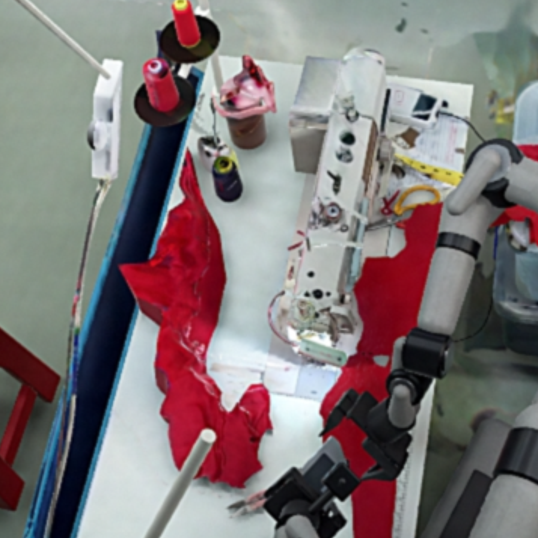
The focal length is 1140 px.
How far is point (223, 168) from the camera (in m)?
2.118
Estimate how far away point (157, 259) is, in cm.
209.5
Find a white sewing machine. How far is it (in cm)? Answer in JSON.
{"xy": [309, 296], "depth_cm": 185.2}
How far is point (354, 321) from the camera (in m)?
1.842
